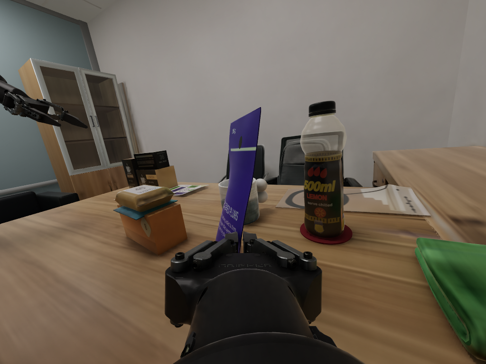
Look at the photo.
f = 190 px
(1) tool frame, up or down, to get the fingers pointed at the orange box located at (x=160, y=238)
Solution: For pointing at the orange box located at (x=160, y=238), the required vertical shift in the end effector's frame is down.
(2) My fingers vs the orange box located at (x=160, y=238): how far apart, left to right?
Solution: Relative to the jaws, the side-to-side position of the orange box located at (x=160, y=238) is 144 millimetres to the left.
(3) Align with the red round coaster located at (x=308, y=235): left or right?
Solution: The lateral correction needed for the red round coaster located at (x=308, y=235) is to the right.
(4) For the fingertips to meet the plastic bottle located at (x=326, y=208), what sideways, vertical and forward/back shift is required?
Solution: In the tool frame, the plastic bottle located at (x=326, y=208) is offset from the fingertips by 148 millimetres to the right, 18 millimetres up and 79 millimetres forward.
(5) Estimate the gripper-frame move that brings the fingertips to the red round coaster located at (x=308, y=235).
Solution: The TCP reaches the red round coaster located at (x=308, y=235) after a tool-frame translation of 132 millimetres to the right, 38 millimetres down and 113 millimetres forward.
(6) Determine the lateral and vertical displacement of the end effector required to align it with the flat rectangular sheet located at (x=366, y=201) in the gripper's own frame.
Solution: Pointing the fingers straight at the flat rectangular sheet located at (x=366, y=201) calls for a shift of 322 millimetres to the right and 13 millimetres up.
